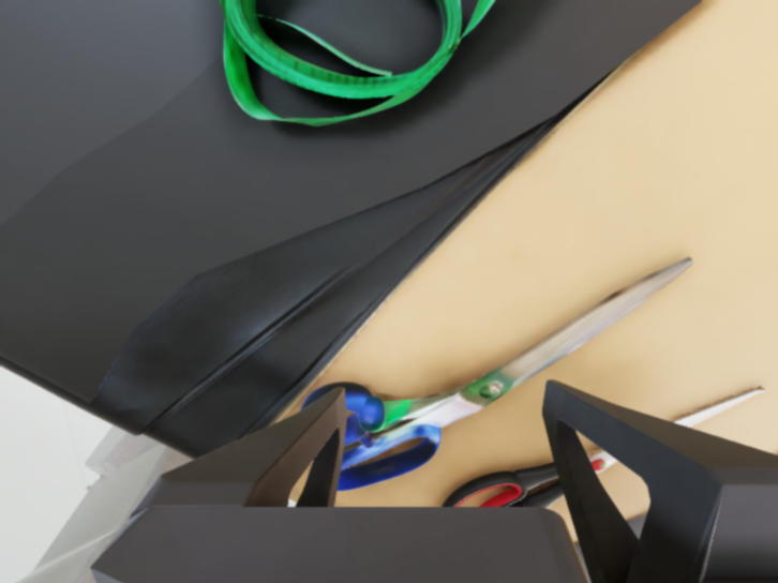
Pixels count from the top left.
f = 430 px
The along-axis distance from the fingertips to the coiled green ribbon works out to 1.6 inches.
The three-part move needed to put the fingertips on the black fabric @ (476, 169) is 0.7 inches to the right, 2.8 inches up and 2.8 inches forward.
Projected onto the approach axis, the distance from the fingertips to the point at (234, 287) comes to 3.0 inches.
